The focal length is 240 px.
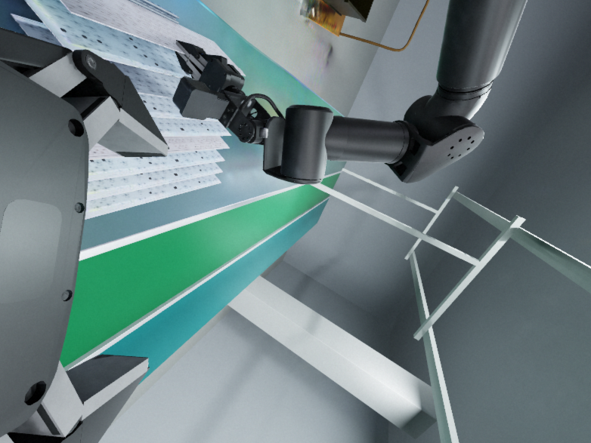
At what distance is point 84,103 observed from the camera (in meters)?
0.086

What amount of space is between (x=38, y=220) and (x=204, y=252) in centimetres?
116.5

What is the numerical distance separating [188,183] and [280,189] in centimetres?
103.8

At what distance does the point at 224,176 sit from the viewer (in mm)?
960

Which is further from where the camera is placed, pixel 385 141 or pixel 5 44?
pixel 385 141

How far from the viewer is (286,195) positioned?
1853 millimetres

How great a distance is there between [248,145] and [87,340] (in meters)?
0.898

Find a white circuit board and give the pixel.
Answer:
(159, 29)

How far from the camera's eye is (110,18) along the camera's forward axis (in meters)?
0.318

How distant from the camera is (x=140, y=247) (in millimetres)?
746

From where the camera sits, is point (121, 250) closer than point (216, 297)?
Yes

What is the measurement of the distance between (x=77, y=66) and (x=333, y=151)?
35.4 centimetres

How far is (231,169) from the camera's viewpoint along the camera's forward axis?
0.981 metres

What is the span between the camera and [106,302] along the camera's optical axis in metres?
0.728

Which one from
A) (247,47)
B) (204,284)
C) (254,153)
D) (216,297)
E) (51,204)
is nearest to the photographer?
(51,204)

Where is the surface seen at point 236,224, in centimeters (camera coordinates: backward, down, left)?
(-130.7, 1.8, 34.5)

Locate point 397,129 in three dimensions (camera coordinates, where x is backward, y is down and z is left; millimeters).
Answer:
(-434, -163, -175)

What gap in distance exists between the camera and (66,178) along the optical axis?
6.0 cm
